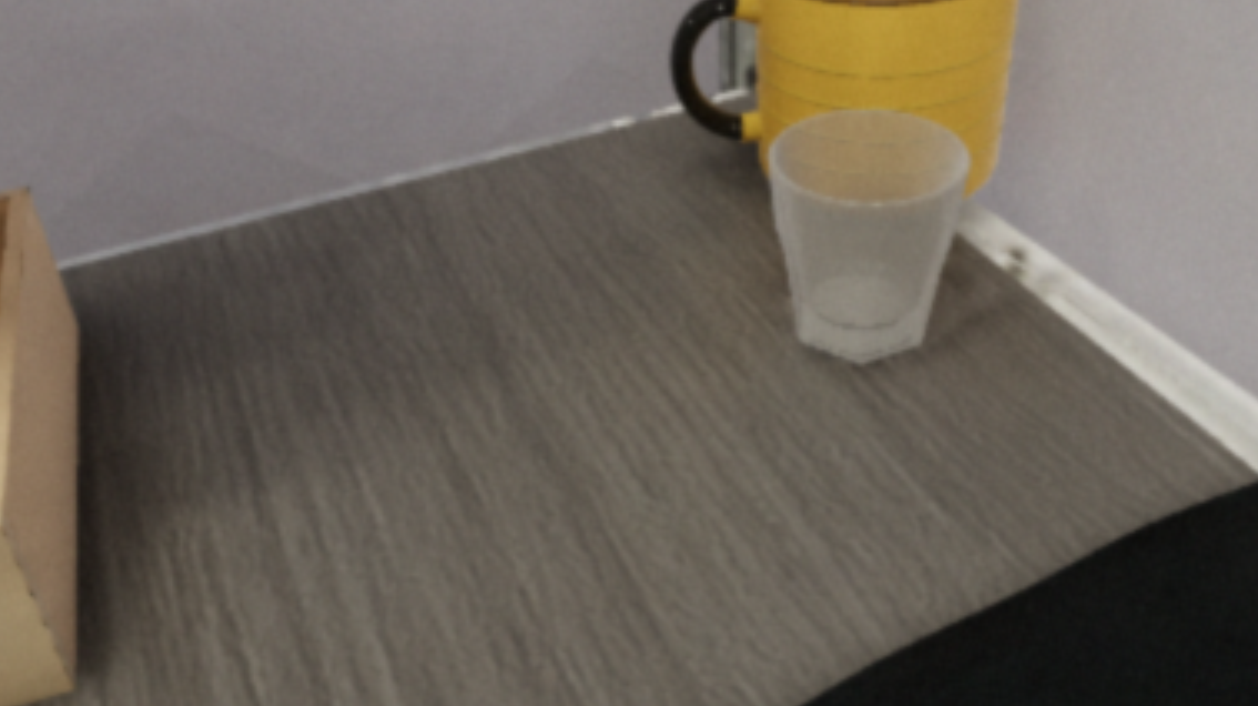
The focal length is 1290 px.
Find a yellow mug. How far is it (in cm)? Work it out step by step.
Position in the image: (873, 21)
Endpoints: (679, 20), (1011, 60)
Span in pixels = √((1011 − 679)² + (60 − 20)²) = 334 px
Actual span ≈ 11.1 cm
Distance from the camera = focal length × actual span / span in pixels = 1290 × 11.1 / 334 = 42.9 cm
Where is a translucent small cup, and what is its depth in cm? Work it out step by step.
Position in the image: (866, 261)
Endpoints: (825, 350), (880, 110)
Span in pixels = √((880 − 825)² + (350 − 110)²) = 246 px
Actual span ≈ 7.5 cm
Distance from the camera = focal length × actual span / span in pixels = 1290 × 7.5 / 246 = 39.3 cm
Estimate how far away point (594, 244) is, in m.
0.46
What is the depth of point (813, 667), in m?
0.30
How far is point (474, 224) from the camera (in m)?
0.48
